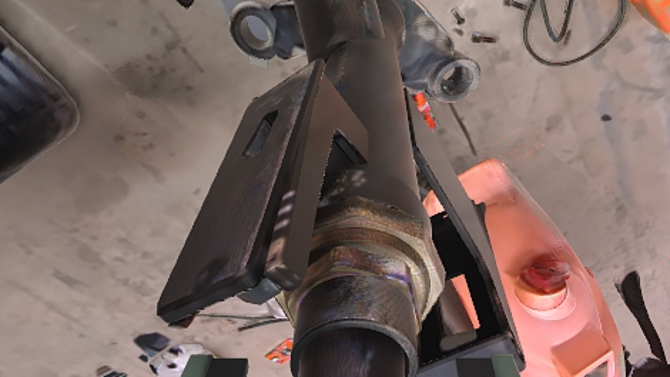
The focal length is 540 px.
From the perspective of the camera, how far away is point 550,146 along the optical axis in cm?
88.9

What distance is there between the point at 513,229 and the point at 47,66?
1.849 ft

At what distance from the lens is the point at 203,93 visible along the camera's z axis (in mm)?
710

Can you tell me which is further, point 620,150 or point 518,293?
point 620,150

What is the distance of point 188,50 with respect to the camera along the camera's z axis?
2.196ft

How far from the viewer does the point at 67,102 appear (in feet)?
2.178

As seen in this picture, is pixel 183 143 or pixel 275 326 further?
pixel 275 326

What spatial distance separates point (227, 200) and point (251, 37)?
320 mm

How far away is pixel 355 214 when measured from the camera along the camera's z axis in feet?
0.443

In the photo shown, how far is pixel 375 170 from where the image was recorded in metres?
0.154

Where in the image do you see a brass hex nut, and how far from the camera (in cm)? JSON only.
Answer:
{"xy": [324, 269], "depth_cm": 13.0}

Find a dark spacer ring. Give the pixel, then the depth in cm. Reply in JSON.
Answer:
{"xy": [362, 310], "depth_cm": 11.9}

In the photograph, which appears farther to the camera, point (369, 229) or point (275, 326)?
point (275, 326)

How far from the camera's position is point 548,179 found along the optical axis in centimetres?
93.9

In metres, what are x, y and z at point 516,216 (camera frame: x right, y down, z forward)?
(0.199, 0.030, 0.583)

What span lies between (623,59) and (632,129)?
15.5 cm

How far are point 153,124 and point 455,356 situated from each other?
614mm

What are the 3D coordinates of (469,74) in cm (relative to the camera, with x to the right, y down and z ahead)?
(10.0, -8.4, 39.2)

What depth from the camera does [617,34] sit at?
77.0 cm
